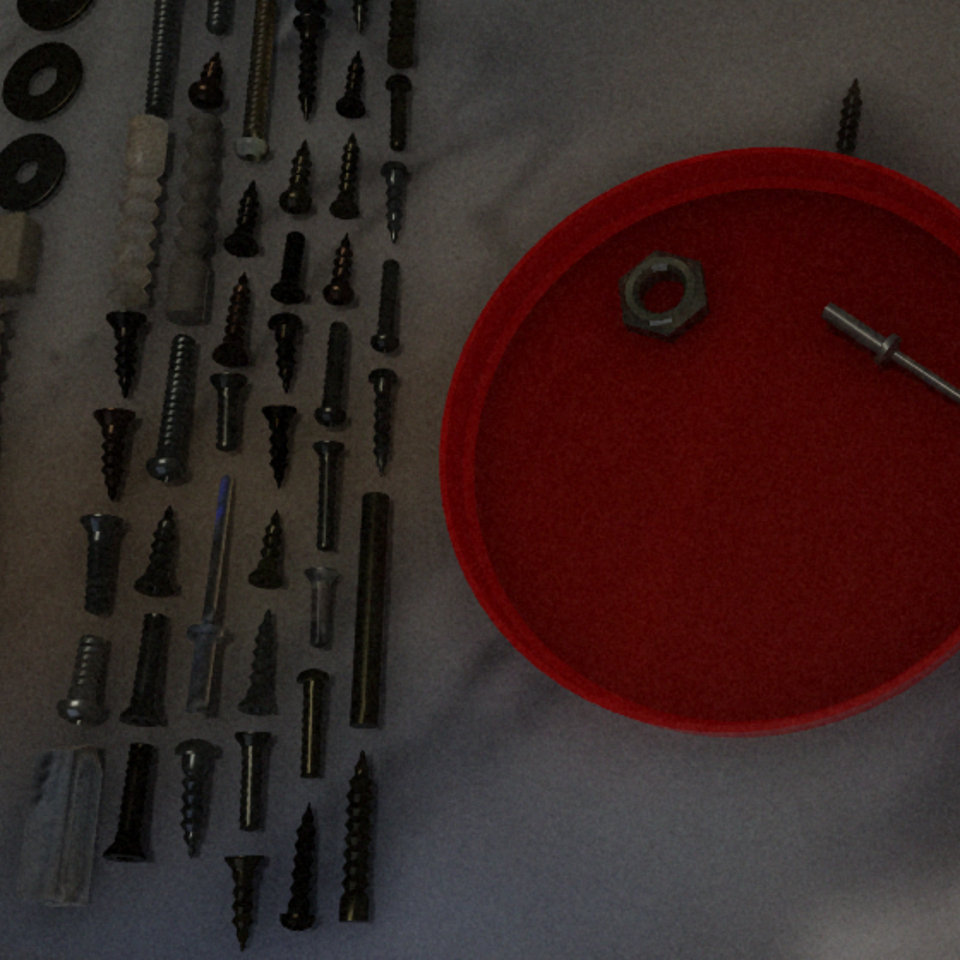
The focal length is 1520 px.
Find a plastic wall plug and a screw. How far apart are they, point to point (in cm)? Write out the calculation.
Plastic wall plug: pixel (136, 258), depth ~ 30.9 cm
Screw: pixel (331, 381), depth ~ 28.7 cm
Offset in the image plane ~ 5.1 cm
Depth offset = 30.9 - 28.7 = 2.2 cm
Total distance = sqrt(offset in the image plane**2 + depth offset**2) = sqrt(5.1**2 + 2.2**2) = 5.6 cm
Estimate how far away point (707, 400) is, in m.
0.267
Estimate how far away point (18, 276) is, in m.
0.317
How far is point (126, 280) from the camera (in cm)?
30.7
